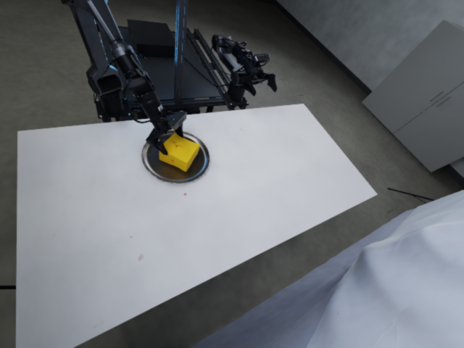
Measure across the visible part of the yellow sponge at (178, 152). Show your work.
Real size ≈ 11.5 cm
Edges: (172, 165), (185, 138)
Size in pixels = √((185 - 172)² + (165 - 138)²) = 30 px
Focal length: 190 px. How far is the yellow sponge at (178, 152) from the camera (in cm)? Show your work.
Distance from the camera = focal length · real size / size in pixels = 190 · 11.5 / 30 = 72.8 cm
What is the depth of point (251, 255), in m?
0.671
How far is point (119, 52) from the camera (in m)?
0.510
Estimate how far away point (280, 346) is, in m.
0.635
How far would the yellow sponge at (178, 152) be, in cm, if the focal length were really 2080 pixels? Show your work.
Distance from the camera = focal length · real size / size in pixels = 2080 · 11.5 / 30 = 797.3 cm
